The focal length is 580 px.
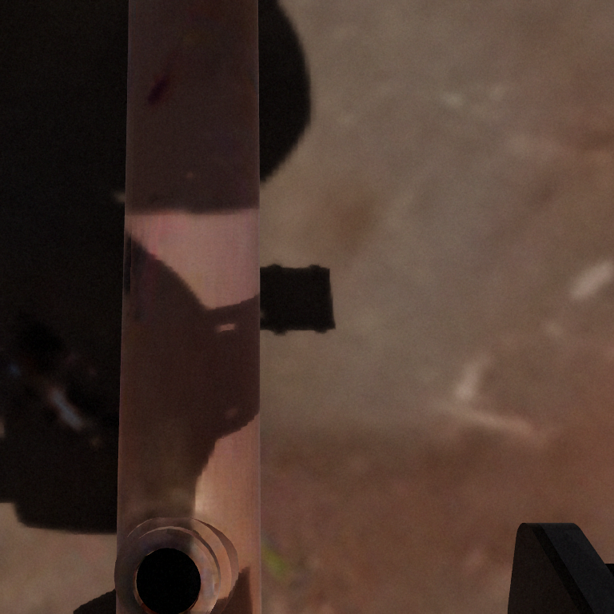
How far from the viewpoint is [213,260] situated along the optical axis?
169 millimetres

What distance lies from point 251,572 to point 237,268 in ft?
0.291

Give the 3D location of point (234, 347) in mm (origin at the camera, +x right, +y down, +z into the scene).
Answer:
(-21, 12, 171)

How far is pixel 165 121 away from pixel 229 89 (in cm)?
2.2

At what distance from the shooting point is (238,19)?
184 millimetres

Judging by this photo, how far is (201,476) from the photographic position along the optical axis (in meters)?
0.161

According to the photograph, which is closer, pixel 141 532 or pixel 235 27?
pixel 141 532

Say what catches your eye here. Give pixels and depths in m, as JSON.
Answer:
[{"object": "rusty brown pipe", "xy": [209, 209], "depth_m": 0.171}]

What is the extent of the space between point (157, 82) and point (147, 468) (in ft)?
0.370

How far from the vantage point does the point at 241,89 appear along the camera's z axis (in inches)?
7.18

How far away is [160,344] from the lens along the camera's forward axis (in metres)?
0.165

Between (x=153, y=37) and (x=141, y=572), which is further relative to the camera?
(x=153, y=37)

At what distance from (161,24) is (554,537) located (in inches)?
6.72

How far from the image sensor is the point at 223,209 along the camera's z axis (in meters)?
0.173

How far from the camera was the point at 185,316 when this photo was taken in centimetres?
16.5

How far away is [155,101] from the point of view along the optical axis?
174 millimetres

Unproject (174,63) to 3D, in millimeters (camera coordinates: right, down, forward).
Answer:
(-40, -73, 174)
